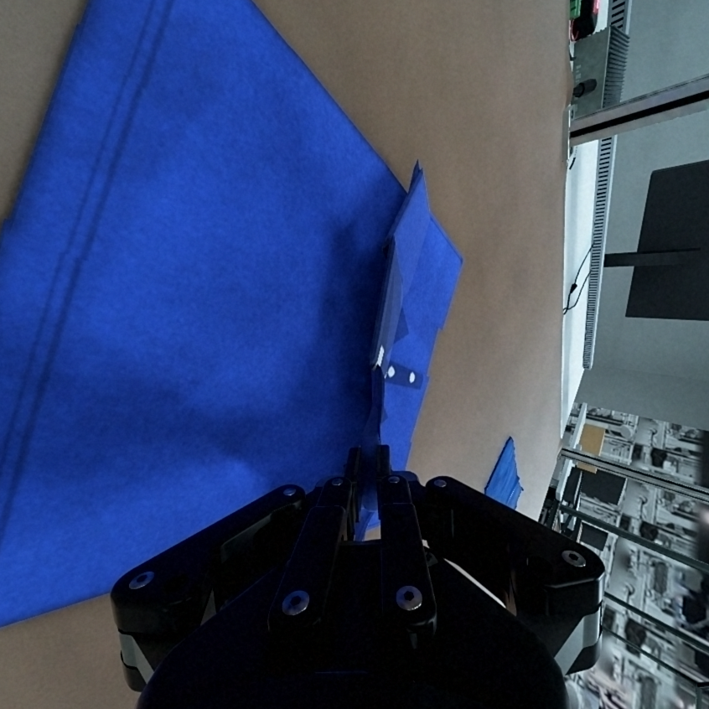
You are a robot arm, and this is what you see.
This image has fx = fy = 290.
Q: Taking depth into account, what's the distance between the blue towel at pixel (497, 489) and the spot at (525, 68) (cm)?
A: Around 70 centimetres
Q: Measure the spot at (489, 526) to the spot at (116, 501), straight line. Answer in cm.
A: Around 16 centimetres
Q: If you measured straight from the spot at (450, 209) to the spot at (527, 173) with a ruler, what would you get (cm)?
A: Around 26 centimetres
Q: So how far away from us is the spot at (116, 501) in this picture (cm)?
A: Around 14 centimetres
Q: In three-dimensional space, how far apart are the spot at (605, 209) and the spot at (470, 504) (cm)?
A: Around 127 centimetres
